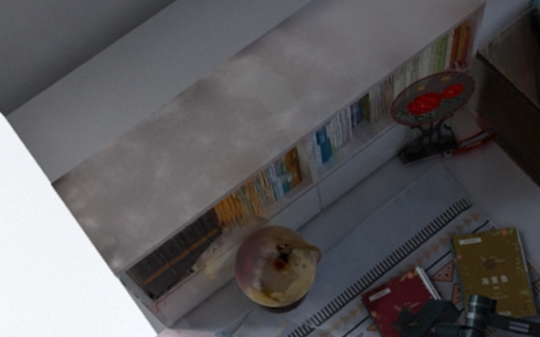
How far from the camera would you say pixel <422, 220> is? Reply in plain English.
Along the camera's viewing axis, pixel <422, 220> is 6.9 ft out.
Estimate the camera's range to pixel <40, 83>. Reply in plain English.
The distance from the camera to pixel <40, 83> is 10.7 ft.
Distance between the embroidered round fan at <435, 91> and the low bookshelf at <212, 282> please
Reply in plain English.
Between the embroidered round fan at <435, 91> and the low bookshelf at <212, 282>, the distance is 2.4 ft.
Give me the depth of the globe at <271, 273>. Reply in plain English.
The photo places the globe at <271, 273> at a depth of 6.0 ft.
